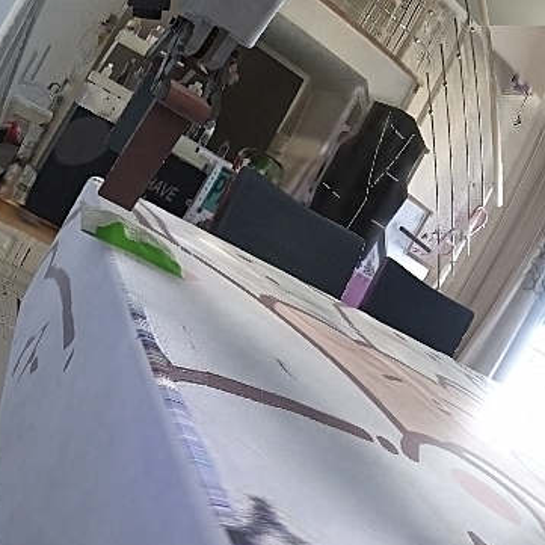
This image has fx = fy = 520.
- When you look at this picture and think about how far things are from the camera, which would you say is nearer, the point at (148,82) or the point at (163,112)? Reply in plain English.
- The nearer one is the point at (163,112).
- Looking at this photo, what's the depth of the point at (153,243)? Reply in plain English.
- Its depth is about 31.6 centimeters.
- How far does the point at (221,71) lie from the point of view of this shot? Reply in plain English.
- Somewhere near 24.9 centimeters.
- How far is the green white sachet at (124,237) from where the picture was taken? Reply in plain English.
- About 28.8 centimeters from the camera.
- Tell me how far it is between the point at (148,82) and the green white sachet at (124,237). Reply in plain English.
- Around 10.9 centimeters.
- Find the distance between the point at (222,3) and the camera. Reply in plain English.
- The camera is 22.9 centimeters from the point at (222,3).
- How far is the point at (153,243) away from the point at (222,3)? Reply in plain English.
- The distance is about 15.3 centimeters.
